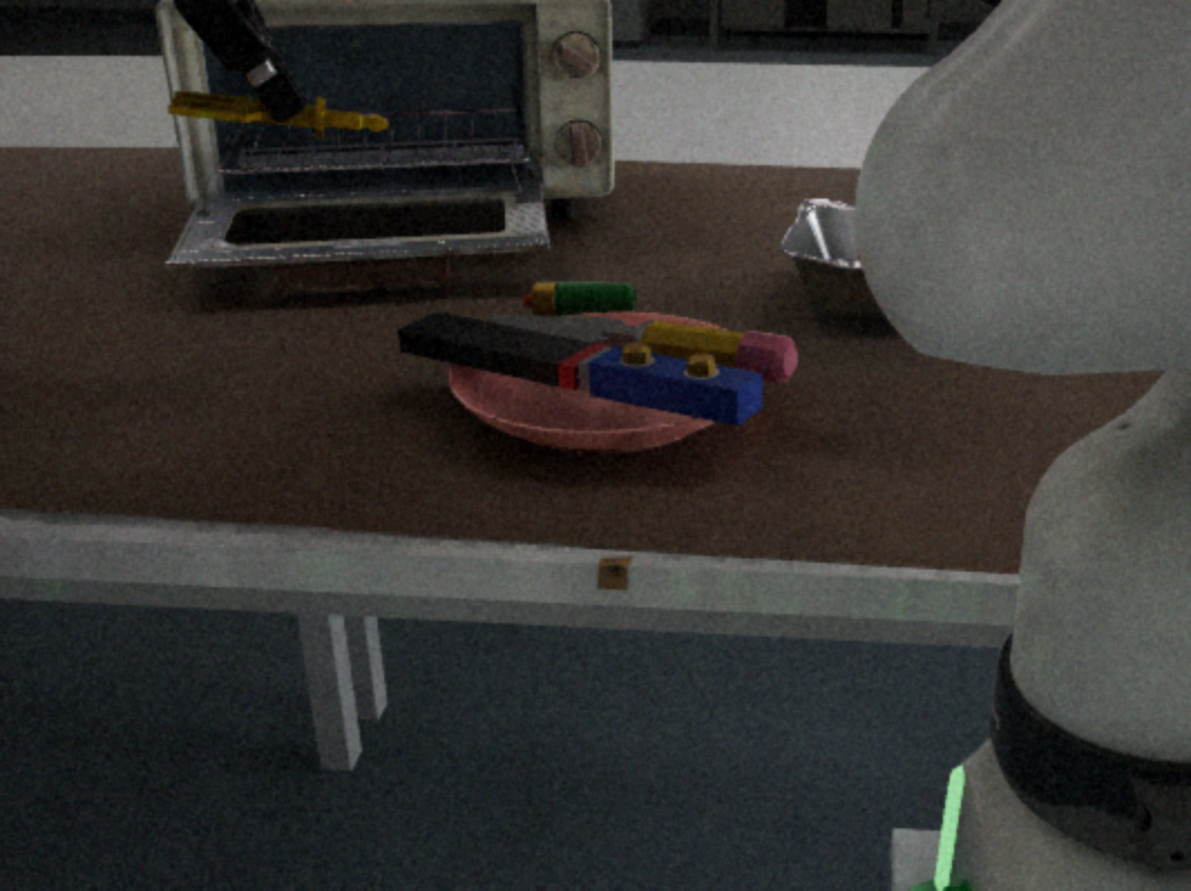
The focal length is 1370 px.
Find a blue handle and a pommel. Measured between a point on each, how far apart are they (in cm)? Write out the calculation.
Blue handle: at (669, 391), depth: about 79.1 cm
Pommel: at (769, 362), depth: about 81.5 cm
Offset in the image plane: about 6.2 cm
Depth offset = 81.5 - 79.1 = 2.4 cm
Straight-line distance = sqrt(offset in the image plane^2 + depth offset^2) = sqrt(6.2^2 + 2.4^2) = 6.6 cm
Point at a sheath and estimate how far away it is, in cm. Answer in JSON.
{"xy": [454, 345], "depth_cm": 85.9}
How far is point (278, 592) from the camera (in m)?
0.777
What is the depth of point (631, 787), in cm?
168.1
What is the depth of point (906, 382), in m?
0.914
